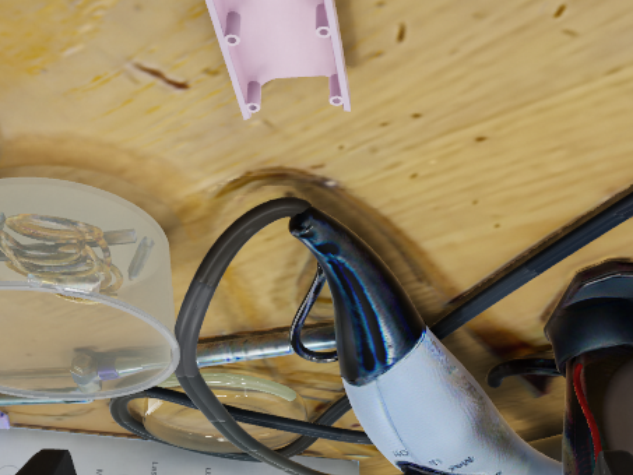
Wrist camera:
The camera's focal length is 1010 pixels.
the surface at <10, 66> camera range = 22 cm
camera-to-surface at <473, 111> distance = 23 cm
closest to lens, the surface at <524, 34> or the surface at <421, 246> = the surface at <524, 34>
